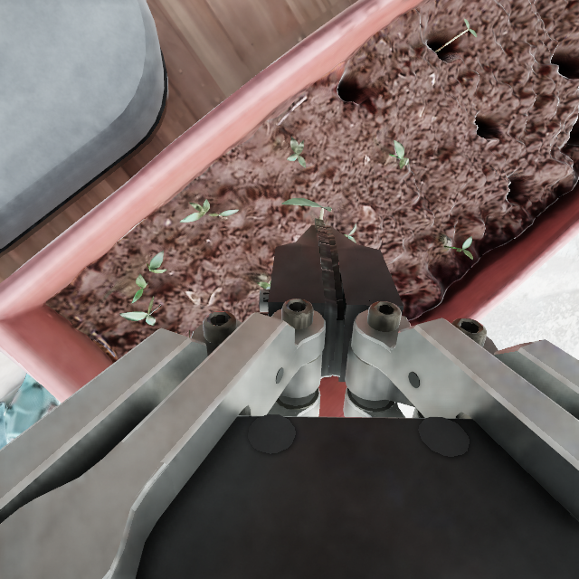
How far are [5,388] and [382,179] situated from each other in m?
0.359

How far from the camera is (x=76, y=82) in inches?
20.24

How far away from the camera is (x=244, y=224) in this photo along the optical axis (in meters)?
0.257

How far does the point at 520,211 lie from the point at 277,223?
0.184 m

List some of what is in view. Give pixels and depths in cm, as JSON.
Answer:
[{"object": "terracotta planter", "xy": [63, 367], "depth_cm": 20.0}]

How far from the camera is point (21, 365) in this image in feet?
0.645

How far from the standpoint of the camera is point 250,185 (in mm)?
253

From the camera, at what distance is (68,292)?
230mm

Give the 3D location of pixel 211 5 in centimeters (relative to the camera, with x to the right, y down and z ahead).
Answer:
(-15.6, -56.6, 78.0)

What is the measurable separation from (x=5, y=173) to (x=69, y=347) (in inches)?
17.10

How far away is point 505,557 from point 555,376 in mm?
22

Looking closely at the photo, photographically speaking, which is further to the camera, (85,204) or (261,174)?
(85,204)

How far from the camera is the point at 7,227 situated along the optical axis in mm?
587

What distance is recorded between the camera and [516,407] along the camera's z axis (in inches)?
1.67

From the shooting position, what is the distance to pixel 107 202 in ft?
0.638

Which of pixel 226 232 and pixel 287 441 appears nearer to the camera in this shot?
pixel 287 441

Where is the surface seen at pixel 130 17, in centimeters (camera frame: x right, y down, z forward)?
(-21.5, -36.7, 52.8)

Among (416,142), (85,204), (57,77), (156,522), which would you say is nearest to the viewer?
(156,522)
